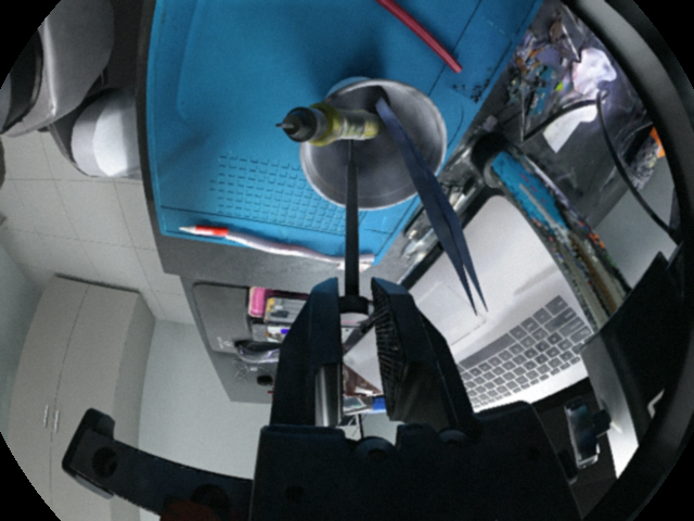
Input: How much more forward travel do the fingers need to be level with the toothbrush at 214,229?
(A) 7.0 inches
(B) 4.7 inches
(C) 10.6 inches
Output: (B) 4.7 inches
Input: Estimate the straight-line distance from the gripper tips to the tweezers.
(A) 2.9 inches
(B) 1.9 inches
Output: (B) 1.9 inches
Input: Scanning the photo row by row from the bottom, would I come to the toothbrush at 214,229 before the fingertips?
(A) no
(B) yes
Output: (A) no
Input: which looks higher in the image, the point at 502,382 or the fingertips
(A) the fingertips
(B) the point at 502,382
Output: (A) the fingertips
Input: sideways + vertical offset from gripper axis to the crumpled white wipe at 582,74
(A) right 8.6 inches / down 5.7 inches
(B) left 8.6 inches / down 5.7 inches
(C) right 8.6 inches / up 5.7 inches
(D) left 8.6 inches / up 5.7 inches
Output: (C) right 8.6 inches / up 5.7 inches
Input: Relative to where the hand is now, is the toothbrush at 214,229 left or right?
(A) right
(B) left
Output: (B) left
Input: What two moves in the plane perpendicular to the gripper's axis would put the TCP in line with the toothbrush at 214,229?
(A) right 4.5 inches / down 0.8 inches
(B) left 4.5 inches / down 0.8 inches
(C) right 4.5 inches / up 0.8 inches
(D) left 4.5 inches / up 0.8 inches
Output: (B) left 4.5 inches / down 0.8 inches
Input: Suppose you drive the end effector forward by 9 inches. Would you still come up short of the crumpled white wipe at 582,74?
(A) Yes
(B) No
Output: (B) No
